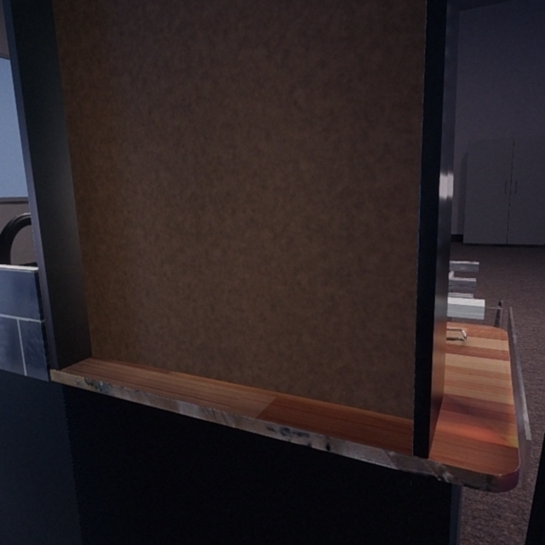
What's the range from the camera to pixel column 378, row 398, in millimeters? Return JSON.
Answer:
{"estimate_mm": 305}
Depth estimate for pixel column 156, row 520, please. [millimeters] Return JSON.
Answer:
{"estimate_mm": 389}
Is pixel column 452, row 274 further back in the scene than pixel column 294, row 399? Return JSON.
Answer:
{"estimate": true}
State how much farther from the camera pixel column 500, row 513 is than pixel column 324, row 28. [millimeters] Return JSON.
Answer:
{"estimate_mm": 627}
